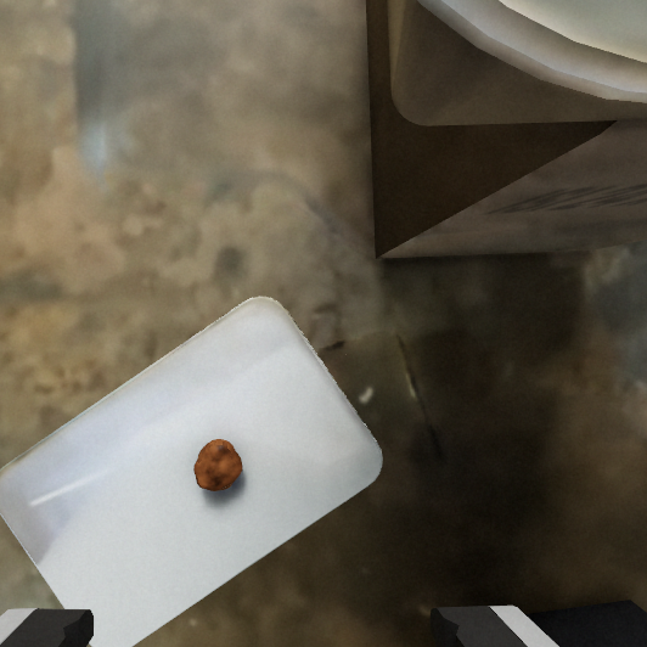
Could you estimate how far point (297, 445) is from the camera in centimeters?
21.8 cm

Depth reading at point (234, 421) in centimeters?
21.1 cm

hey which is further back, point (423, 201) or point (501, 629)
point (423, 201)

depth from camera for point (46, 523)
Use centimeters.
19.3 cm

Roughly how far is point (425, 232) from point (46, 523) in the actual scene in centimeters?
25.5 cm

